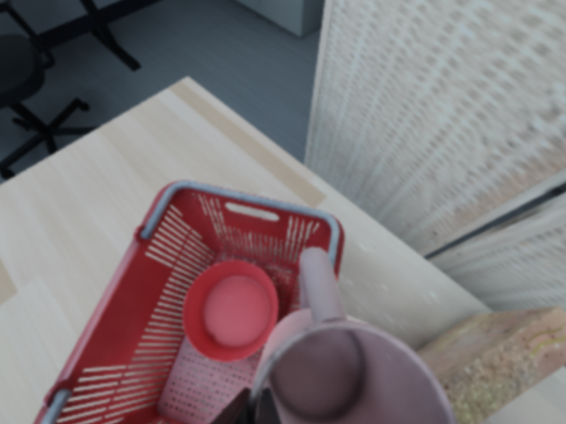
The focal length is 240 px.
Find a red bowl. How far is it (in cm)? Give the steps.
Pixel: (220, 322)
Opposite edges: (183, 311), (278, 311)
Apparent span = 278 - 183 = 95 px
Actual span ≈ 11.8 cm
Depth = focal length · actual span / apparent span = 240 · 11.8 / 95 = 29.8 cm
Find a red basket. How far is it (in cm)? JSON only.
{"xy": [140, 280], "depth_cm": 24.5}
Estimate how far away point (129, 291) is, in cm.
23.5
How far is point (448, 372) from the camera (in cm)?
21.4
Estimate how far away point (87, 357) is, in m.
0.21
